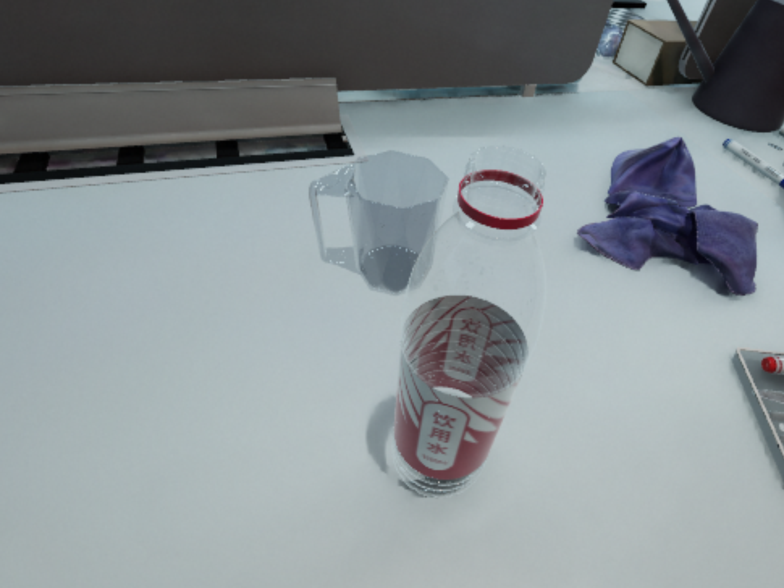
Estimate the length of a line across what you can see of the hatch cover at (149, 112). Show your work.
True size ≈ 6.5 cm
Endpoints: (148, 82), (152, 143)
Apparent size = √((152 - 148)² + (143 - 82)²) = 61 px
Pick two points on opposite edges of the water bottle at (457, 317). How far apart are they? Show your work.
True size ≈ 6.0 cm
Endpoints: (402, 304), (538, 338)
Apparent size = √((538 - 402)² + (338 - 304)²) = 140 px
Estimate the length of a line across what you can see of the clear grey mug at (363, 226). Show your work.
True size ≈ 11.1 cm
Endpoints: (342, 267), (402, 152)
Apparent size = √((402 - 342)² + (267 - 152)²) = 130 px
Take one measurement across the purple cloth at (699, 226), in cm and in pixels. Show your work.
True size ≈ 18.1 cm
Endpoints: (611, 180), (756, 256)
Apparent size = √((756 - 611)² + (256 - 180)²) = 164 px
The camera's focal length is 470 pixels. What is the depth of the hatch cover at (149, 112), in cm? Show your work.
Distance = focal length · true size / apparent size = 470 · 6.5 / 61 = 50.1 cm
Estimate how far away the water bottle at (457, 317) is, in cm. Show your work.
Distance = focal length · true size / apparent size = 470 · 6.0 / 140 = 20.1 cm
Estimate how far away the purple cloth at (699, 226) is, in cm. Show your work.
Distance = focal length · true size / apparent size = 470 · 18.1 / 164 = 51.9 cm
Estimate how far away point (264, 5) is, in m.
0.537
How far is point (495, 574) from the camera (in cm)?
27.7
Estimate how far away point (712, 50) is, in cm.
82.3
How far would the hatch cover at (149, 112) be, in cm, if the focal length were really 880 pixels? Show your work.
Distance = focal length · true size / apparent size = 880 · 6.5 / 61 = 93.8 cm
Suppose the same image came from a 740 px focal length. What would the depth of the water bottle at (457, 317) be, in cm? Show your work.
Distance = focal length · true size / apparent size = 740 · 6.0 / 140 = 31.7 cm
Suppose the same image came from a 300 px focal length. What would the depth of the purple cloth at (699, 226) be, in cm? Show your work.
Distance = focal length · true size / apparent size = 300 · 18.1 / 164 = 33.1 cm
